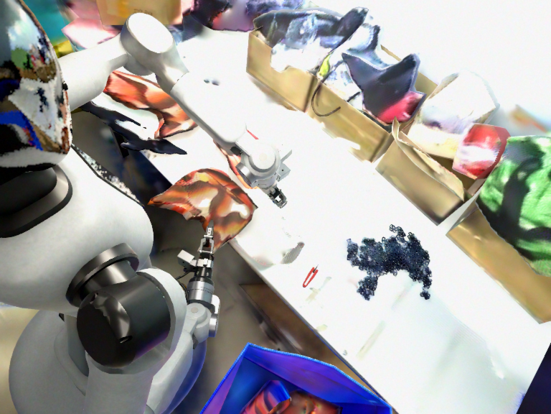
What distance is the dark pouch at (383, 86) from the camera at?
A: 172 centimetres B: 84 centimetres C: 120 centimetres
C
Say the depth of the spot at pixel (116, 227).
A: 31 centimetres B: 78 centimetres C: 49 centimetres
C
Which one is closer up, the spot at pixel (308, 80) or the spot at pixel (101, 261)?
A: the spot at pixel (308, 80) B: the spot at pixel (101, 261)
B
Is the spot at pixel (231, 226) nearer the camera than the spot at pixel (155, 86), or is it the reverse?
A: the spot at pixel (155, 86) B: the spot at pixel (231, 226)
B
Which one's further back, the spot at pixel (407, 188) or the spot at pixel (492, 131)?
A: the spot at pixel (407, 188) B: the spot at pixel (492, 131)
A
Give the 3D distance separating the dark pouch at (383, 86) and the spot at pixel (492, 131).
A: 62 centimetres B: 36 centimetres
B
